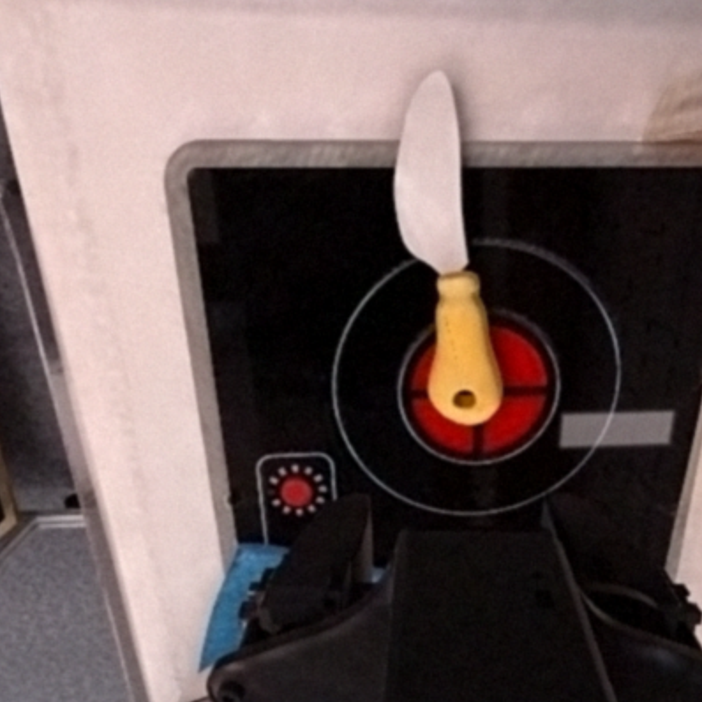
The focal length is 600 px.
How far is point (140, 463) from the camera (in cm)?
23.1
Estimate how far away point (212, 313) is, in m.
0.207
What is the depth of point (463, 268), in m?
0.208
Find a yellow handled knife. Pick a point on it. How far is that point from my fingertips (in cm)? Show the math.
Where the fingertips would meet: pixel (455, 519), depth ≈ 17.5 cm
Yellow handled knife: pixel (454, 365), depth ≈ 20.4 cm
Forward = object depth − fingertip depth = 20.4 − 17.5 = 2.9 cm
Right of the fingertips ≈ 0.1 cm
Down from the fingertips ≈ -4.8 cm
Total distance = √(forward² + right² + down²) = √(2.9² + 0.1² + (-4.8)²) = 5.6 cm
